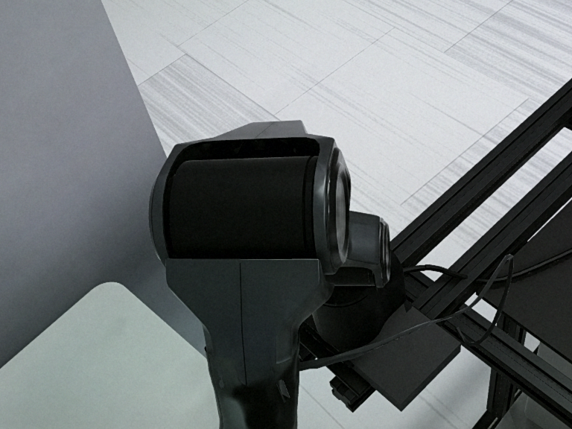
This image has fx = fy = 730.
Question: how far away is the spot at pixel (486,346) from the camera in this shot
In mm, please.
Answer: Approximately 765 mm

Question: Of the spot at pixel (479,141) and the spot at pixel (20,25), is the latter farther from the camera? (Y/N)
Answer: N

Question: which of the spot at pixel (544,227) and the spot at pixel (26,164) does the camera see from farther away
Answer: The spot at pixel (544,227)

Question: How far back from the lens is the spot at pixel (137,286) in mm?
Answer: Approximately 952 mm

